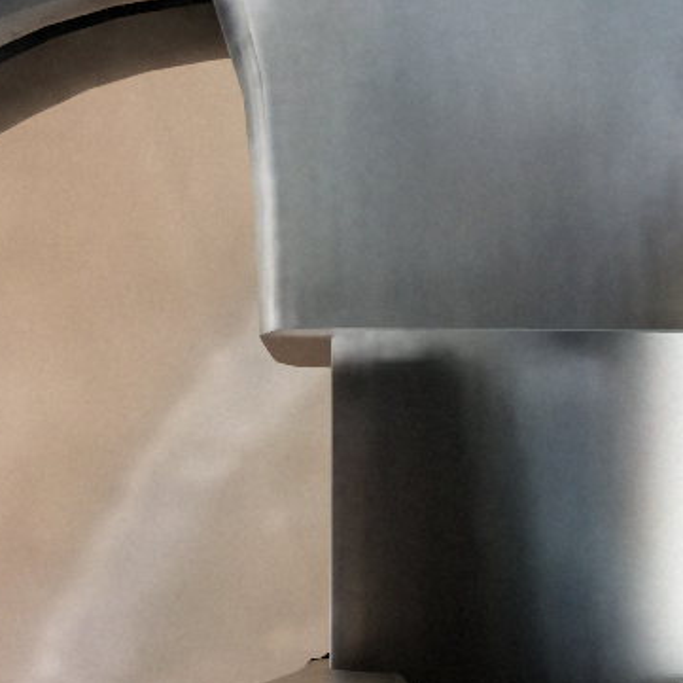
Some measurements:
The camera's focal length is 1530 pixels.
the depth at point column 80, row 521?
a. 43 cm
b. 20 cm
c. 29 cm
b
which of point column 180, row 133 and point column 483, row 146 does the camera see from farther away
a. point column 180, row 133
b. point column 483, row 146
a
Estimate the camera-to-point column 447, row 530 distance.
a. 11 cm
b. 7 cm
b
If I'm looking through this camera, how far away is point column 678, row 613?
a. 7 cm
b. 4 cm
a
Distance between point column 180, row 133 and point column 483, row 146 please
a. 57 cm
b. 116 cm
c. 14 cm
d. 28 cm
c
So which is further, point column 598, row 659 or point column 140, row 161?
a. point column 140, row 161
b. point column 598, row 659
a
